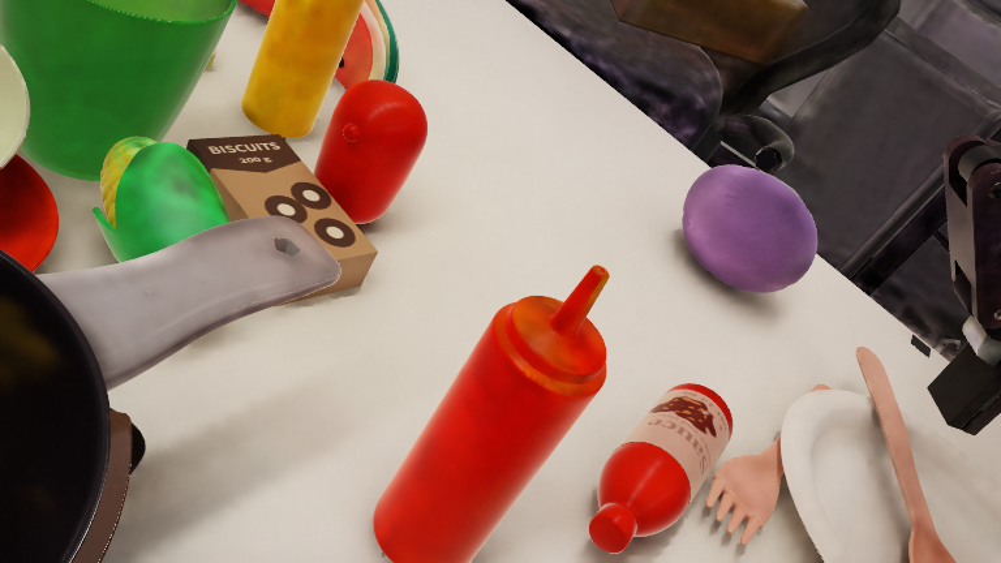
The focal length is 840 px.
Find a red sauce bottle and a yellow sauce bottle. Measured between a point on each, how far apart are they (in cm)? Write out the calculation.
Red sauce bottle: pixel (514, 361), depth ≈ 21.2 cm
Yellow sauce bottle: pixel (286, 111), depth ≈ 39.0 cm
Difference in the image plane ≈ 14.3 cm
Depth difference = 39.0 - 21.2 = 17.8 cm
Straight-line distance = sqrt(difference in the image plane^2 + depth difference^2) = sqrt(14.3^2 + 17.8^2) = 22.8 cm
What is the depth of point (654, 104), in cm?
94.1
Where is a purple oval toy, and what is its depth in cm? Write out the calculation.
Pixel: (737, 202)
Edge pixels: (689, 190), (808, 269)
Span in the image = sqrt((808 - 689)^2 + (269 - 190)^2) = 143 px
Physical span ≈ 8.0 cm
Distance = focal length * physical span / span in the image = 840 * 8.0 / 143 = 47.0 cm
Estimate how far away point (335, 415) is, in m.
0.292
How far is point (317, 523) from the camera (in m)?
0.257
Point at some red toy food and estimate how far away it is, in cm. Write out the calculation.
Pixel: (352, 144)
Edge pixels: (327, 129), (411, 171)
Span in the image = sqrt((411 - 327)^2 + (171 - 129)^2) = 94 px
Physical span ≈ 3.9 cm
Distance = focal length * physical span / span in the image = 840 * 3.9 / 94 = 34.9 cm
